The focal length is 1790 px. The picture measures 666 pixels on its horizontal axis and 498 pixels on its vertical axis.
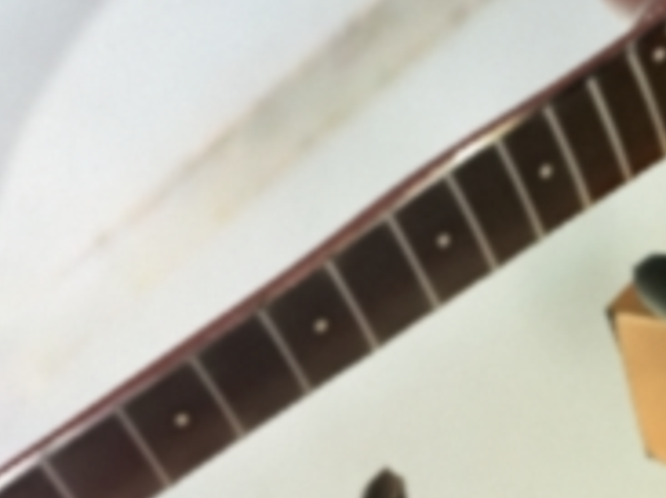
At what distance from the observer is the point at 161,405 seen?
63.2 cm

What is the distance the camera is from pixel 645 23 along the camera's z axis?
2.187 feet

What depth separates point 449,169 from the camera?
644 millimetres

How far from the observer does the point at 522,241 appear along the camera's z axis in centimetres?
66.7

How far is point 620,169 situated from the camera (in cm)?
67.1

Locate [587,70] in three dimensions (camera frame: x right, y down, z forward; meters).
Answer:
(0.093, -0.065, 0.659)

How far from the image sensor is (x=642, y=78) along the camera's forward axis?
66.1 cm

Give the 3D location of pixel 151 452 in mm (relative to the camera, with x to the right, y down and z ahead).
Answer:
(-65, 73, 636)

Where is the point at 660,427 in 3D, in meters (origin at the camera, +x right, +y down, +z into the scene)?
(0.070, 0.038, 0.390)

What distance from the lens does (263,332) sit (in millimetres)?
637

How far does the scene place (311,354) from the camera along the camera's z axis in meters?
0.648

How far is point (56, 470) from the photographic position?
626 mm
